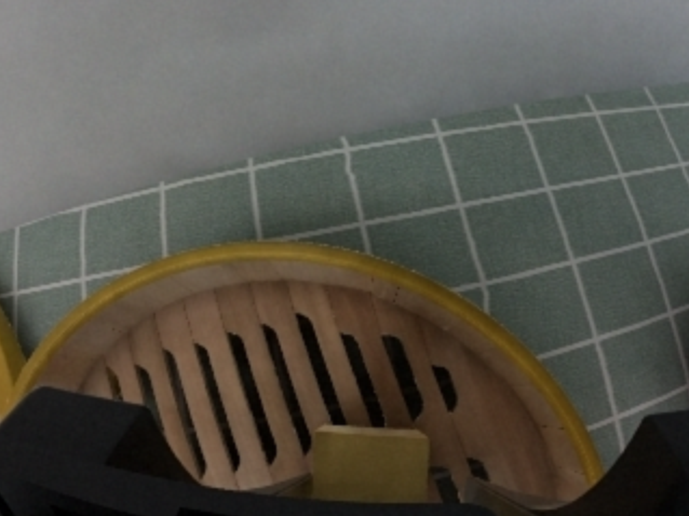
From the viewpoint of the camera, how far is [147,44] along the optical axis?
0.453 feet

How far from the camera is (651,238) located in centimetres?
20.7

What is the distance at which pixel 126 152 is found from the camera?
193 mm

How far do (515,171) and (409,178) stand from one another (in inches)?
2.11

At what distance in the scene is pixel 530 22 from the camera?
0.167 metres

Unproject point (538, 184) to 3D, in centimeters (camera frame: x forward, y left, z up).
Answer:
(21.7, -9.6, 3.6)

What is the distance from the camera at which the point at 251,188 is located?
22.1 cm

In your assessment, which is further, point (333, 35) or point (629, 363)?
point (629, 363)

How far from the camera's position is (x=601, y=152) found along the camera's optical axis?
22.1cm

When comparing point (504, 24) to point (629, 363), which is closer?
point (504, 24)

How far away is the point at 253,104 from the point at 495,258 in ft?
0.415

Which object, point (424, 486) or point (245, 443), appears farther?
point (245, 443)

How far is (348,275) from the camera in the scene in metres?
0.161

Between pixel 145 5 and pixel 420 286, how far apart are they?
12.2 centimetres

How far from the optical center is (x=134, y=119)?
17.4cm

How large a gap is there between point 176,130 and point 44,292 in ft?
0.370

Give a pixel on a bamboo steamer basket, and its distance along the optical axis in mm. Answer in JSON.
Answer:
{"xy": [236, 294], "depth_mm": 180}

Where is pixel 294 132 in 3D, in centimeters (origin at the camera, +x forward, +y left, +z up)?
(21.4, 2.4, 5.8)
